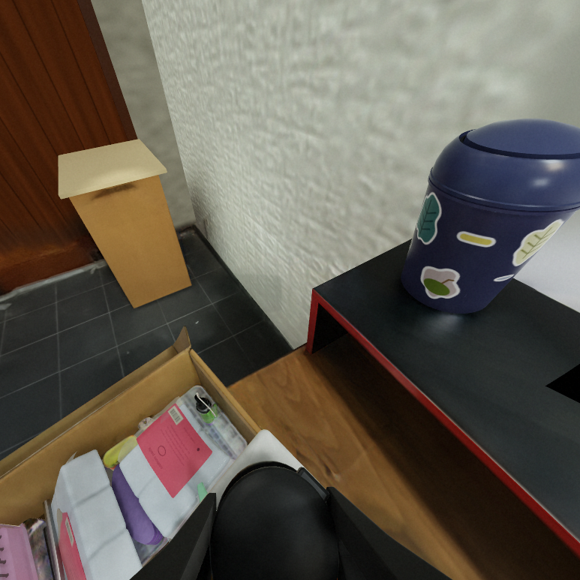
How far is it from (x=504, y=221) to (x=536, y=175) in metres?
0.040

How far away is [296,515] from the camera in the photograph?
88 mm

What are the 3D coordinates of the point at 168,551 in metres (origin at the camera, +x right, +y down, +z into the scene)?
(-0.032, 0.065, 0.062)

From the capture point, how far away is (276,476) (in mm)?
93

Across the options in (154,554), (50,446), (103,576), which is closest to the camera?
(103,576)

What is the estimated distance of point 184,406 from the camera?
338 millimetres

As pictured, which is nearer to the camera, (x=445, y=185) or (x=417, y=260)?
(x=445, y=185)

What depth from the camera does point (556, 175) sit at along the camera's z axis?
0.236 meters

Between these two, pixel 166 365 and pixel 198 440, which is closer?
pixel 198 440

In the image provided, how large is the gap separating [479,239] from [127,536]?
1.489ft

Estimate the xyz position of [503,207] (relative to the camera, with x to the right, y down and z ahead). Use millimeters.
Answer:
(177, -71, 254)

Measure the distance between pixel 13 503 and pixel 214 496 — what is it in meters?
0.367

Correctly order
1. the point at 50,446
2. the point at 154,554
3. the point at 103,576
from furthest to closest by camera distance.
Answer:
the point at 154,554
the point at 50,446
the point at 103,576

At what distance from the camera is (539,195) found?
0.798ft

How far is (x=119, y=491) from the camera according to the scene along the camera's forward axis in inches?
11.08

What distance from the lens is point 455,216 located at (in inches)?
11.14

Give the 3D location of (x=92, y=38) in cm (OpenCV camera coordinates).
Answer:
(-101.1, -126.5, 115.6)

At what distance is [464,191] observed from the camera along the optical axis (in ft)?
0.870

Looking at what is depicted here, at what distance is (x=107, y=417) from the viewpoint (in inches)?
11.72

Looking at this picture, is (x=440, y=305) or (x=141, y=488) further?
(x=440, y=305)

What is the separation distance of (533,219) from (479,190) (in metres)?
0.050

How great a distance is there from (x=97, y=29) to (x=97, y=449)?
73.71 inches

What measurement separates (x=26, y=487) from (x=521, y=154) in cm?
58.7
